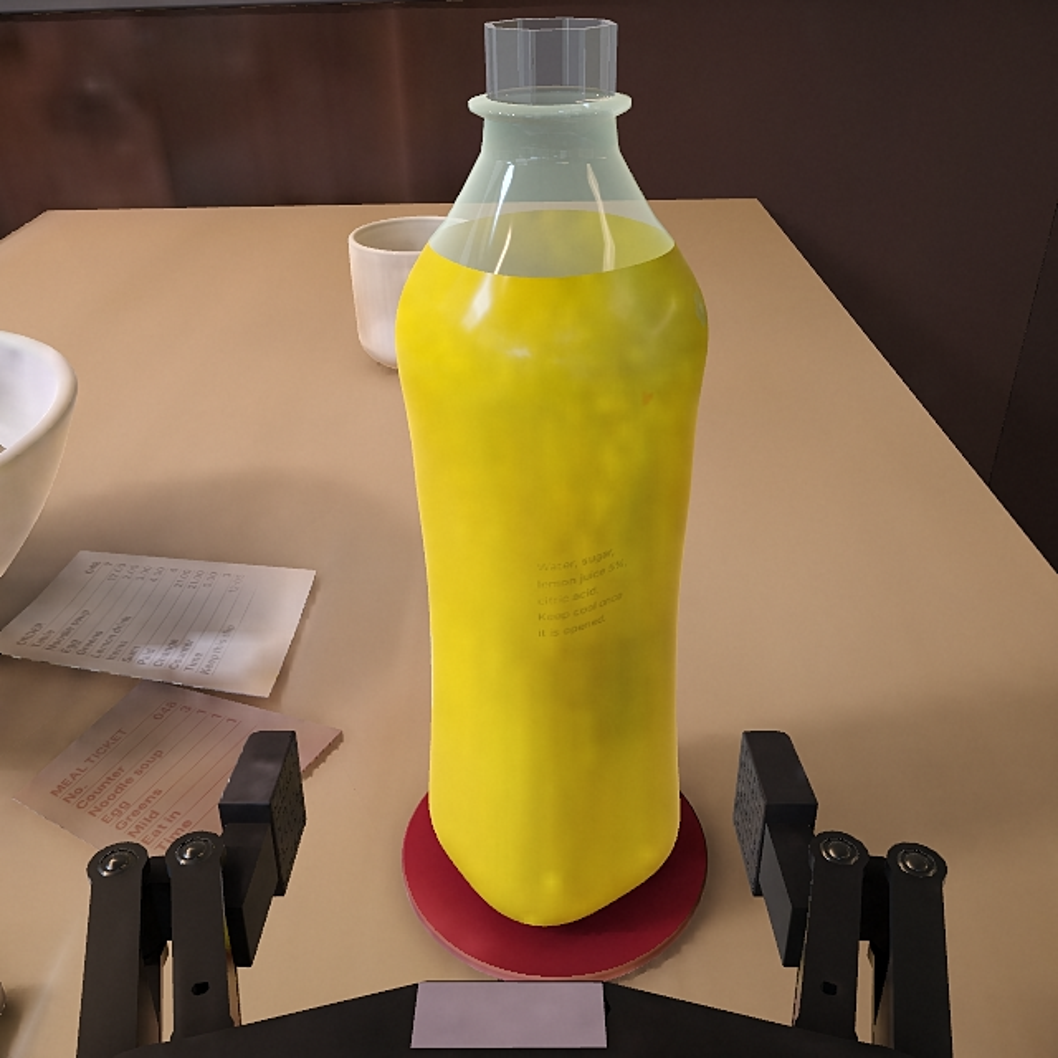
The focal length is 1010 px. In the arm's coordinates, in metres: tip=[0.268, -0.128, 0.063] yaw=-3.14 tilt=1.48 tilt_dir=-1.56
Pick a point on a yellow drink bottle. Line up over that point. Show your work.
Yellow drink bottle: at (548, 220)
Going straight down, the gripper lands: below the picture
Error right in the picture ≈ 0.006 m
Error up in the picture ≈ 0.078 m
Picture right, in the arm's axes = (cos(yaw), sin(yaw)) = (cos(-3.14), sin(-3.14)) = (-1.000, -0.002)
Picture up, in the arm's axes = (-sin(yaw), cos(yaw)) = (0.002, -1.000)
Move = error right × picture right + error up × picture up = 0.006 × (-1.000, -0.002) + 0.078 × (0.002, -1.000) = (-0.006, -0.078) m
Goal = tip + move = (0.268, -0.128) + (-0.006, -0.078) = (0.262, -0.206) m
Length of the move = √((-0.006)² + (-0.078)²) = 0.078 m
Lined up to begin with (within 0.02 m)? 0.078 ≥ 0.02, so no
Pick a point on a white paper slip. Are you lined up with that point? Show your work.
White paper slip: at (104, 624)
Going straight down, the gripper lands: below the picture
Error right in the picture ≈ -0.174 m
Error up in the picture ≈ 0.213 m
Picture right, in the arm's axes = (cos(yaw), sin(yaw)) = (cos(-3.14), sin(-3.14)) = (-1.000, -0.002)
Picture up, in the arm's axes = (-sin(yaw), cos(yaw)) = (0.002, -1.000)
Move = error right × picture right + error up × picture up = -0.174 × (-1.000, -0.002) + 0.213 × (0.002, -1.000) = (0.174, -0.213) m
Goal = tip + move = (0.268, -0.128) + (0.174, -0.213) = (0.442, -0.341) m
Length of the move = √(0.174² + (-0.213)²) = 0.275 m
Lined up (within 0.02 m)? 0.275 ≥ 0.02, so no
